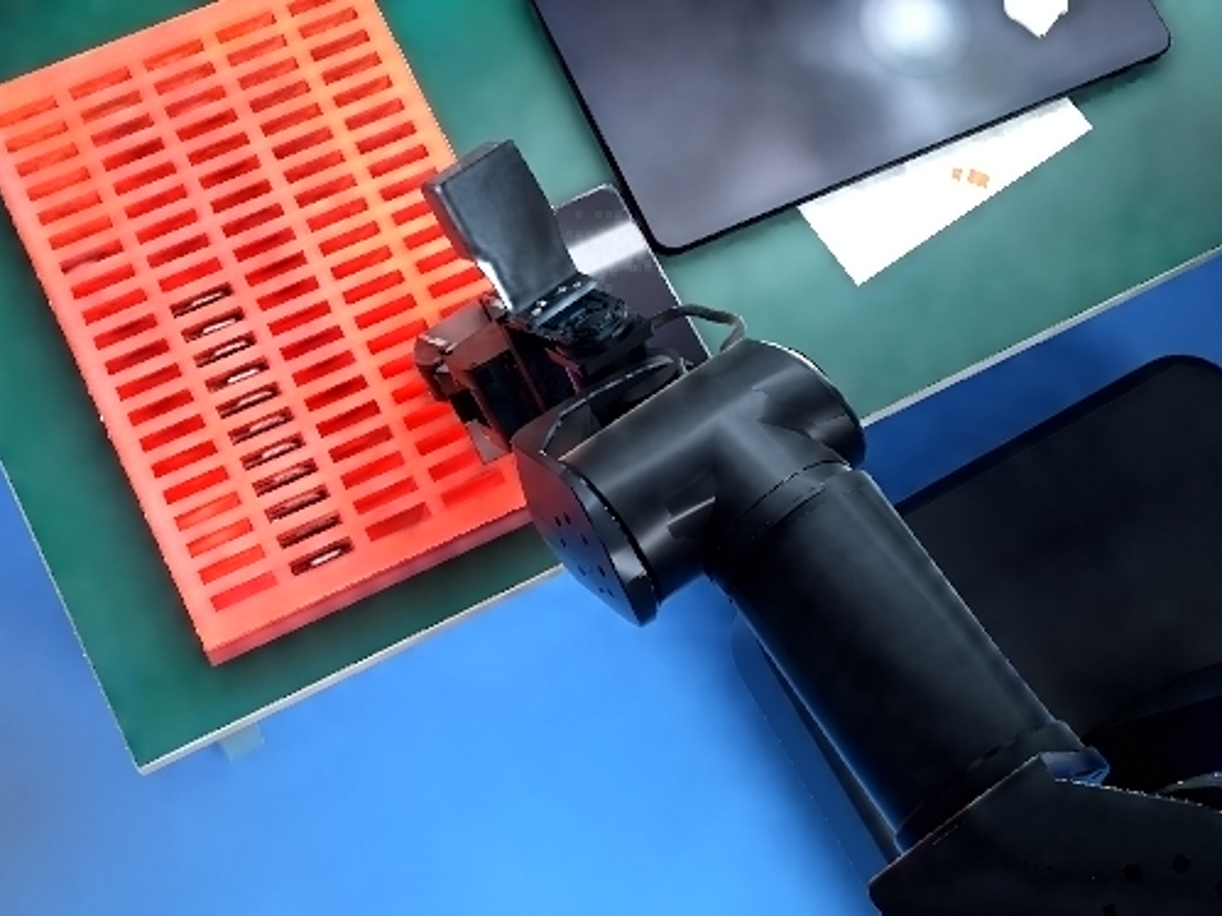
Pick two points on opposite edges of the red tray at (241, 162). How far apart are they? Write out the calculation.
Physical span: about 37.9 cm
Opposite edges: (159, 24), (407, 577)
Span in the image = sqrt((407 - 159)^2 + (577 - 24)^2) = 606 px
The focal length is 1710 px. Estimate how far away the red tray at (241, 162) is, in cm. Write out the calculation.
Distance = focal length * physical span / span in the image = 1710 * 37.9 / 606 = 106.9 cm
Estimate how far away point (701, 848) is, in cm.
178.4
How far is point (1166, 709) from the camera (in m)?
1.467
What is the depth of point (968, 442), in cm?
192.4
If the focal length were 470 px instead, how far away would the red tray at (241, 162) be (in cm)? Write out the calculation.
Distance = focal length * physical span / span in the image = 470 * 37.9 / 606 = 29.4 cm
